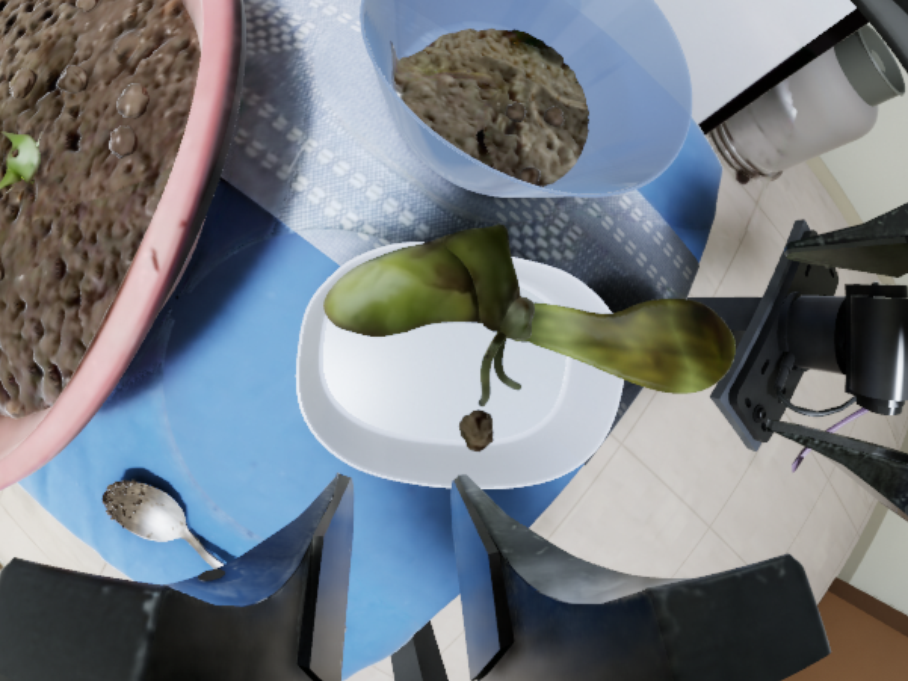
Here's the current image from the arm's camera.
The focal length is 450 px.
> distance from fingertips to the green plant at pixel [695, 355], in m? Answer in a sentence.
The green plant at pixel [695, 355] is located 0.154 m from the end effector's fingertips.
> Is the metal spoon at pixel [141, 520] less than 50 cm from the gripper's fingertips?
yes
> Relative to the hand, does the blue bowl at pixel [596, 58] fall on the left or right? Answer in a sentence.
For alignment with the blue bowl at pixel [596, 58], the direction of travel is right.
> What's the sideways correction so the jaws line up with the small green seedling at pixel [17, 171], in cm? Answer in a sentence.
The horizontal offset in the image from the tool tip to the small green seedling at pixel [17, 171] is 17.7 cm to the left.
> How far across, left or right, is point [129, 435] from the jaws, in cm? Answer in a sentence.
The lateral move that lines the hand up with point [129, 435] is 17.1 cm to the left.
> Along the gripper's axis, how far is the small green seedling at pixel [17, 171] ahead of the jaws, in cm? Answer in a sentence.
The forward offset of the small green seedling at pixel [17, 171] from the gripper's fingertips along the approach axis is 9.3 cm.
